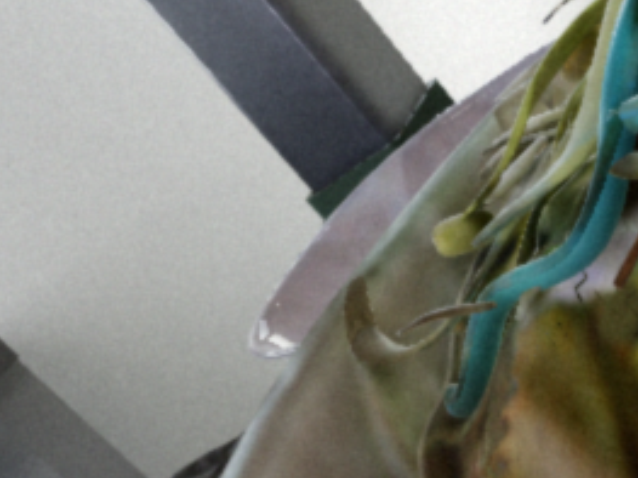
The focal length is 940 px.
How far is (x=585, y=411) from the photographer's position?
0.597ft

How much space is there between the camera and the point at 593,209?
0.18 meters

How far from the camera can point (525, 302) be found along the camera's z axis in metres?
0.20

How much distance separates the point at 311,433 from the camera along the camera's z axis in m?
0.22

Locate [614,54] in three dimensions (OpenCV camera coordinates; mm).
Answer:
(57, -35, 187)

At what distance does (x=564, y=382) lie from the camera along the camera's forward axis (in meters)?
0.19

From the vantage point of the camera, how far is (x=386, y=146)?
935 millimetres

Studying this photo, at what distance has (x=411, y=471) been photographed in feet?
0.73

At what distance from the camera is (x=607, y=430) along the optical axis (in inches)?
7.00

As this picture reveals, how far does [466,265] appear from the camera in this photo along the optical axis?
0.28 metres
